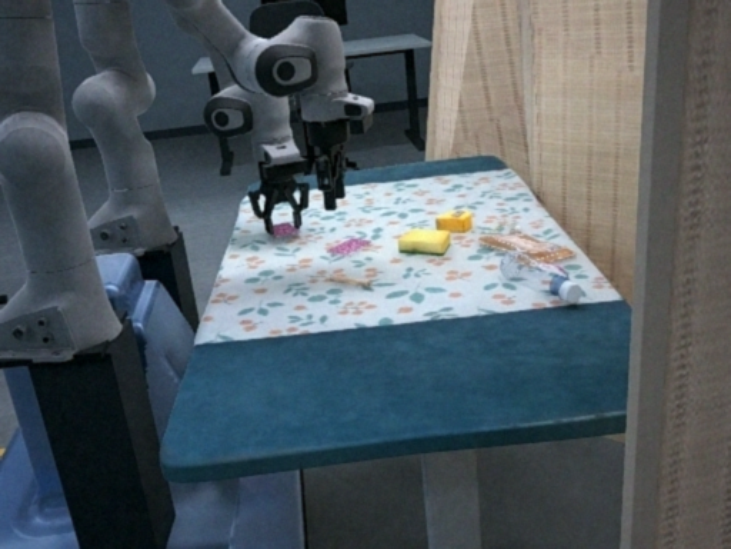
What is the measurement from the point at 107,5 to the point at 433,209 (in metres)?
0.822

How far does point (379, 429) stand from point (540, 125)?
1.167 metres

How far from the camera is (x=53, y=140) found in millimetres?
1174

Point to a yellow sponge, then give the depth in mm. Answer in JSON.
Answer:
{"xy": [420, 246], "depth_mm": 1599}

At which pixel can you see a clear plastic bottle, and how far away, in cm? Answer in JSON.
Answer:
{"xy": [543, 280], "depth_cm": 132.9}

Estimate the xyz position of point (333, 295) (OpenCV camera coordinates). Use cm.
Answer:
(-5.8, 3.8, 145.7)

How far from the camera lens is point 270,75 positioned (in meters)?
1.360

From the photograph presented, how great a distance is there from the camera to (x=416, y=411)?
1.061m

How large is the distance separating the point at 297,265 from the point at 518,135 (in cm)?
107.4

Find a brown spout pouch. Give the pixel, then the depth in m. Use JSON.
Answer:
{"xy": [541, 248], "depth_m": 1.521}

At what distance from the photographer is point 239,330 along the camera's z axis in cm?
135.3

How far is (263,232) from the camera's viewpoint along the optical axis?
6.062 ft

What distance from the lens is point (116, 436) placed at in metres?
1.384

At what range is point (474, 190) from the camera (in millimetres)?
1978

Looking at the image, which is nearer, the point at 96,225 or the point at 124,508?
the point at 124,508

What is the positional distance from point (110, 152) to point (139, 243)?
208mm

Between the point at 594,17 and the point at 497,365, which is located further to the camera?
the point at 594,17

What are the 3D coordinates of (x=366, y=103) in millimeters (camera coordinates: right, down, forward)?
(1, -305, 1438)

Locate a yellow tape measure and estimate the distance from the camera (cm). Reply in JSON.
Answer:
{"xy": [457, 220], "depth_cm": 169.0}

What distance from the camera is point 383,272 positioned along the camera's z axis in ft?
5.043

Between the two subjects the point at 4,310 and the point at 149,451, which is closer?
the point at 4,310
